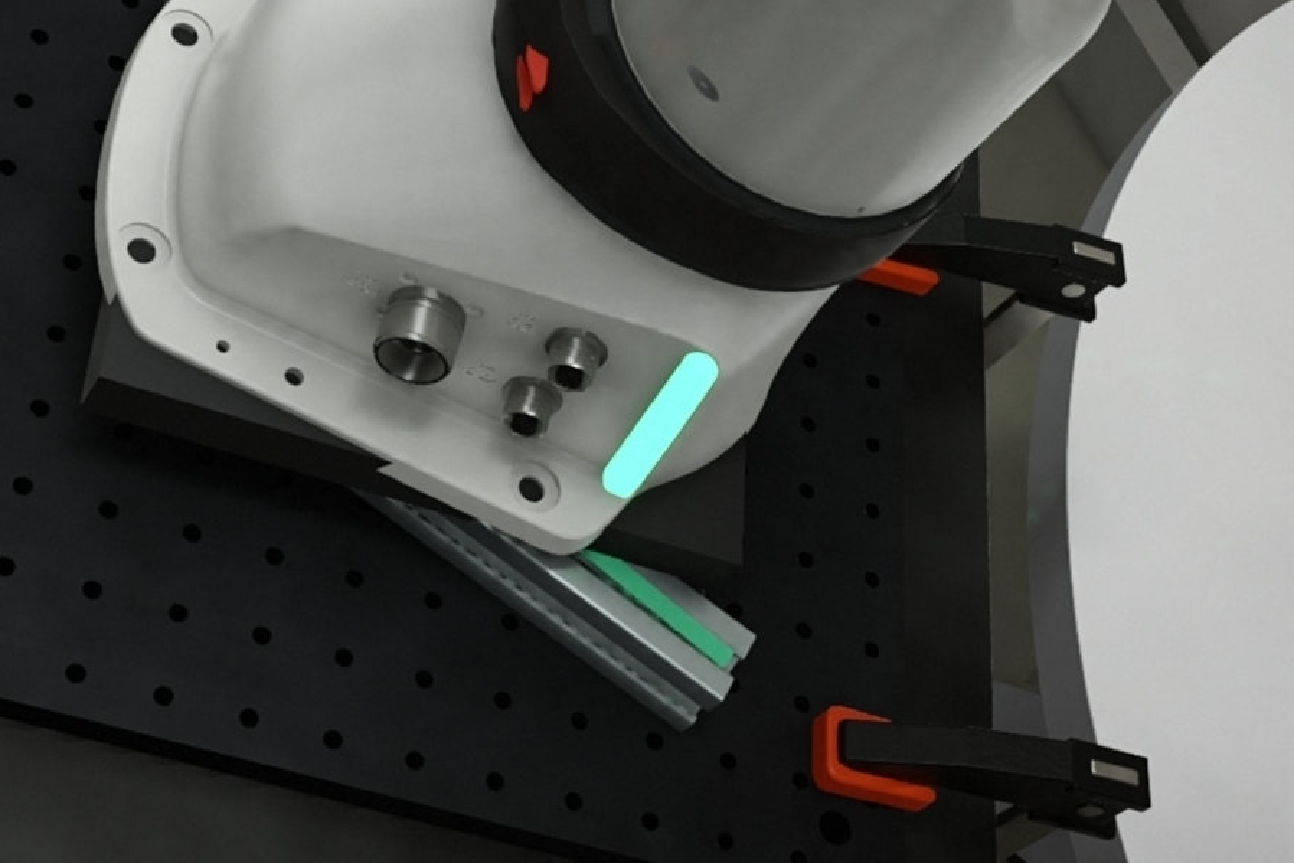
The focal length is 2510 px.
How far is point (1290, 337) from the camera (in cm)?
108.8
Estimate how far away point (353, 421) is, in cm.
72.2
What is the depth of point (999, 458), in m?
1.935
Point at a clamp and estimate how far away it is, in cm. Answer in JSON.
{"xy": [950, 758], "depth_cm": 78.2}
